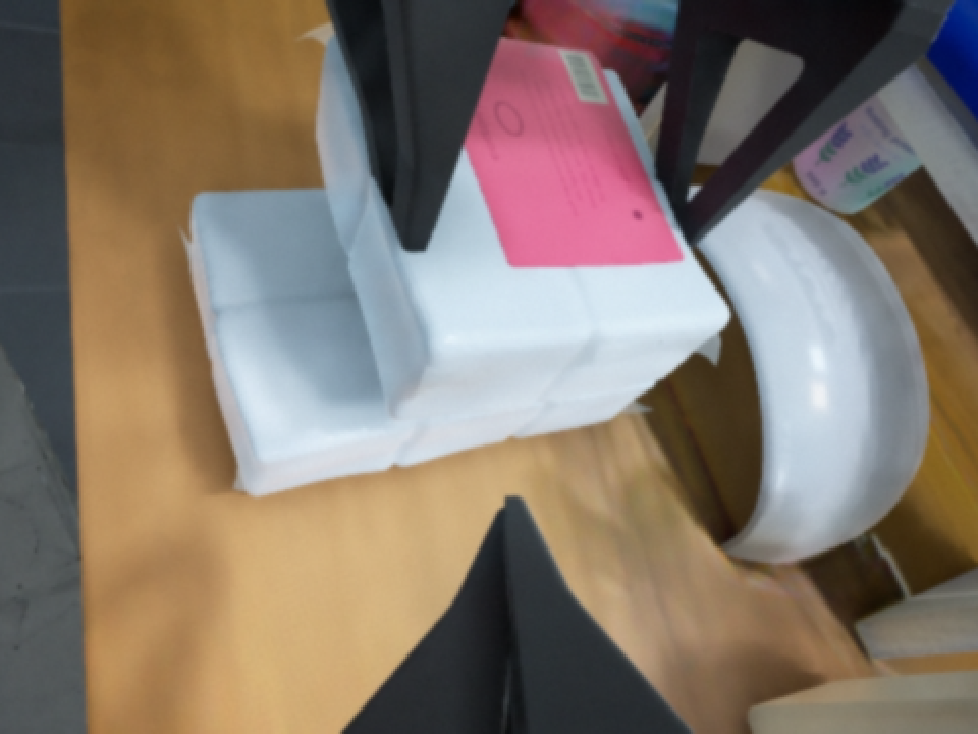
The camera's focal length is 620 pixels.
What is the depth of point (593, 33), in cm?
34.3
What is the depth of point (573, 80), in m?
0.194
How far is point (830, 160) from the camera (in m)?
0.401
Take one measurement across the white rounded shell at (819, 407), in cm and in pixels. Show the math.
True size: about 14.8 cm
Opposite edges: (803, 199), (831, 548)
Size in the image = sqrt((831 - 803)^2 + (548 - 199)^2) = 350 px
